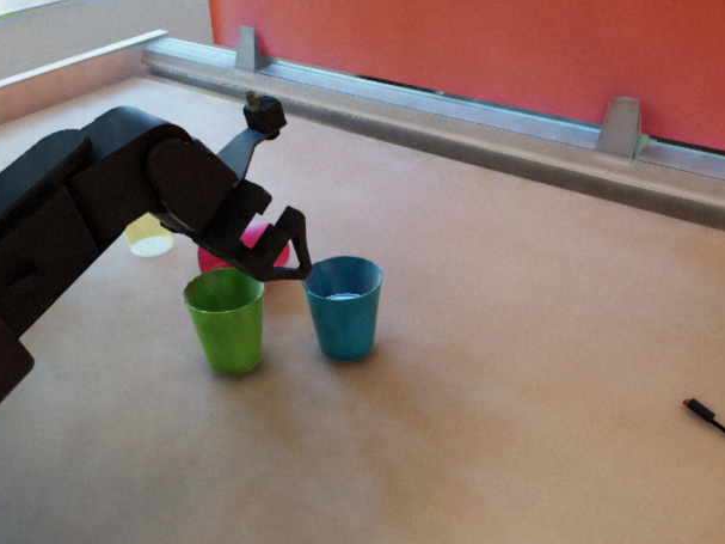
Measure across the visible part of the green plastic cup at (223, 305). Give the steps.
Physical span ≈ 10.5 cm
Edge pixels: (223, 268), (223, 373)
Apparent span = 373 - 268 = 105 px
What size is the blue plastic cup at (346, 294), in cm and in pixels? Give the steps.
Physical span ≈ 10.4 cm
Edge pixels: (336, 257), (363, 357)
Apparent span = √((363 - 336)² + (357 - 257)²) = 104 px
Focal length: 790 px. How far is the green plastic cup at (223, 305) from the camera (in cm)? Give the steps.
Depth = focal length × physical span / apparent span = 790 × 10.5 / 105 = 79.0 cm
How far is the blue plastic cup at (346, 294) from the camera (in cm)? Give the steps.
Depth = focal length × physical span / apparent span = 790 × 10.4 / 104 = 79.0 cm
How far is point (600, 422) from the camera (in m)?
0.70
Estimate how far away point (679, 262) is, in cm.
90.7
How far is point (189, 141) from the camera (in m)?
0.60
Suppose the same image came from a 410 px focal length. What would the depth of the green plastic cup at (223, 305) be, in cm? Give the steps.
Depth = focal length × physical span / apparent span = 410 × 10.5 / 105 = 41.0 cm
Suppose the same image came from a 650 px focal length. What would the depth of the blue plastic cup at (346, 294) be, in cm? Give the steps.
Depth = focal length × physical span / apparent span = 650 × 10.4 / 104 = 65.0 cm
